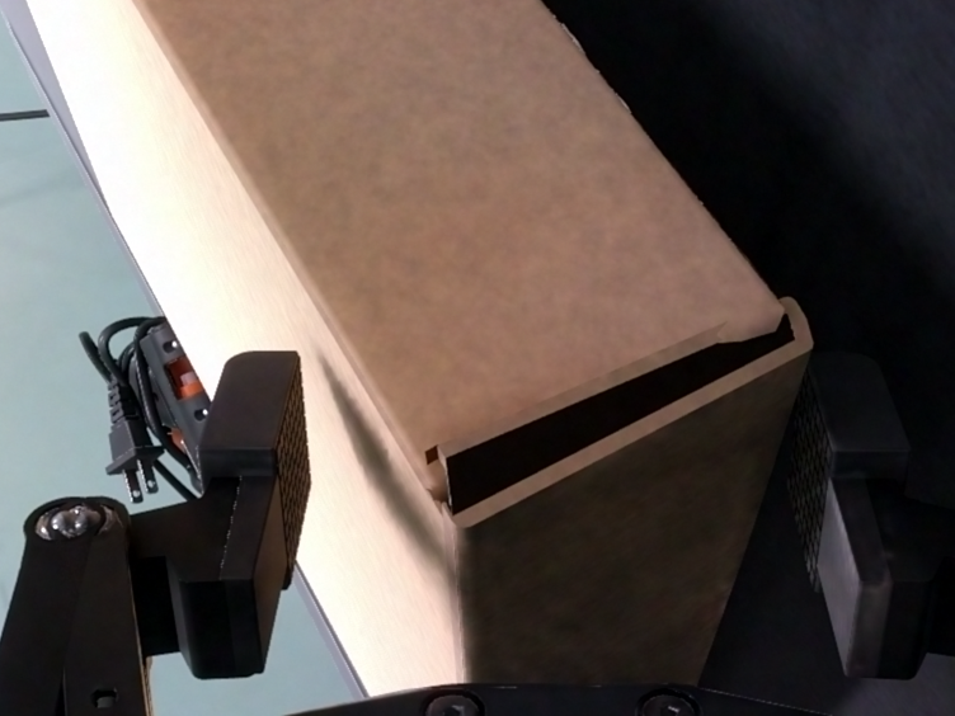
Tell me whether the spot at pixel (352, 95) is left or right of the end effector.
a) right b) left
b
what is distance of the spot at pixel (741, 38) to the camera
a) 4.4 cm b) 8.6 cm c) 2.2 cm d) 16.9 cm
d
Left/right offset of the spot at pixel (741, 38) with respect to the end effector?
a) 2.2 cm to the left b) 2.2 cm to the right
b
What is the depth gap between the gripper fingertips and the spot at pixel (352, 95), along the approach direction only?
1.8 cm
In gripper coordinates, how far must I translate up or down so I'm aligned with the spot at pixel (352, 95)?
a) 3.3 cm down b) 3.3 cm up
b
